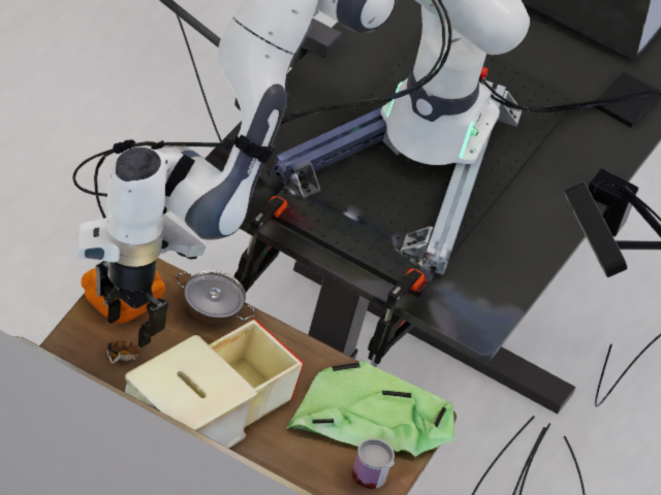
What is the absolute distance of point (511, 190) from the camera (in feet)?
16.294

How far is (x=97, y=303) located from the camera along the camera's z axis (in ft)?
15.270

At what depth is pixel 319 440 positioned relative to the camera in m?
4.578

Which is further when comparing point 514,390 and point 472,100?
point 514,390

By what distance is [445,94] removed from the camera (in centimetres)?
479.4

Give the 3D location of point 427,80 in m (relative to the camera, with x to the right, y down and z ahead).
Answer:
(0.147, -0.254, 4.383)

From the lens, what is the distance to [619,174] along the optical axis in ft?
16.555

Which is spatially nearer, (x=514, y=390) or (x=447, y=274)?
(x=447, y=274)

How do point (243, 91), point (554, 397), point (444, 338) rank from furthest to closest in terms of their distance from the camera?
point (554, 397), point (444, 338), point (243, 91)

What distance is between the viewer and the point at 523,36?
4.648 meters

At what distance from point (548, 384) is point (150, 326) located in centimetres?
139.7

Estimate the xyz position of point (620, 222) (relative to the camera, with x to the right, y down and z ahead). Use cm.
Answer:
(50.2, -4.4, 498.9)

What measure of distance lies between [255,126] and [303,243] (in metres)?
0.457

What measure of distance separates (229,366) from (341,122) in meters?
0.671

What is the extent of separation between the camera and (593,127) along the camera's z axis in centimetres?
512.0

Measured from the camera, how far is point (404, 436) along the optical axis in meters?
4.576

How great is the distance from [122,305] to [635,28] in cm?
115.9
